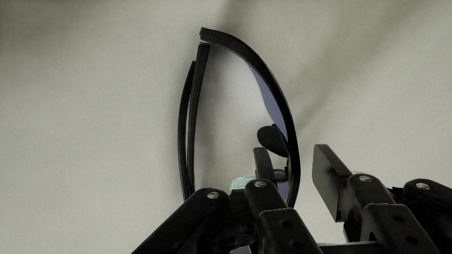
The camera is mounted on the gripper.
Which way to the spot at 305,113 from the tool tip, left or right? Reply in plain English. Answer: The spot at 305,113 lies to the gripper's right.
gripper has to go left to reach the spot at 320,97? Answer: No
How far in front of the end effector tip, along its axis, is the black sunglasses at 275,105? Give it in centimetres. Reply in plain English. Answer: Only counting the approach direction, the black sunglasses at 275,105 is forward of the fingertip plane by 1.2 cm.
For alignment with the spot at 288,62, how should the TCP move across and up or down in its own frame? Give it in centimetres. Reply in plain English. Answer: To center the spot at 288,62 on the tool axis, the gripper moves 0.2 cm right and 4.7 cm up.
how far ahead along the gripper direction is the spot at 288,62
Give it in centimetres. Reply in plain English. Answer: The axial distance from the jaws to the spot at 288,62 is 3.1 cm.
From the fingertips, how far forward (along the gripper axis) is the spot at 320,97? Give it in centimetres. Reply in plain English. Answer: The approach-axis offset between the TCP and the spot at 320,97 is 4.2 cm.
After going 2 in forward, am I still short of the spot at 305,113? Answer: No
